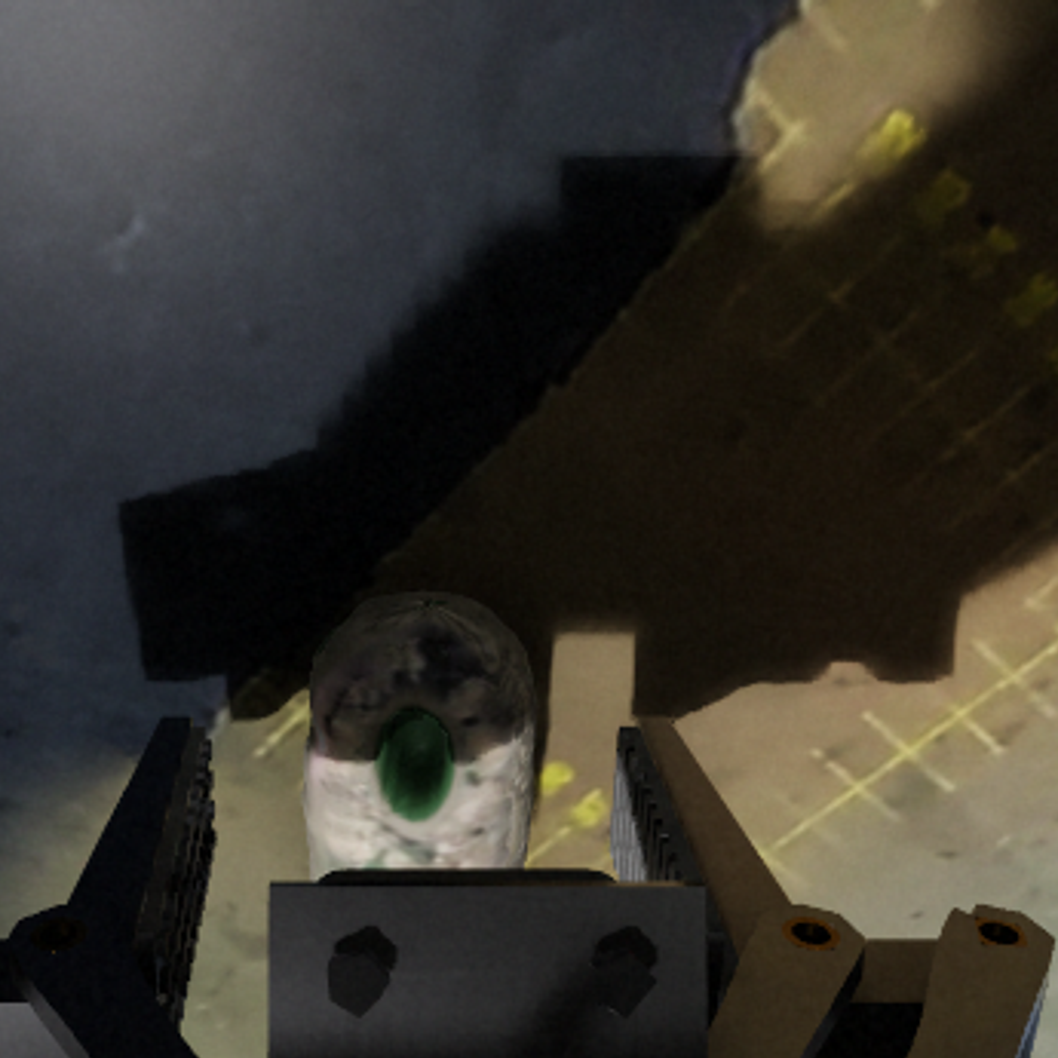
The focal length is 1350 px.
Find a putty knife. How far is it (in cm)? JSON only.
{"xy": [372, 798], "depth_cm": 21.3}
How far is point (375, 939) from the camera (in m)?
0.083
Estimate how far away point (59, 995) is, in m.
0.135
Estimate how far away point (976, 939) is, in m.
0.143
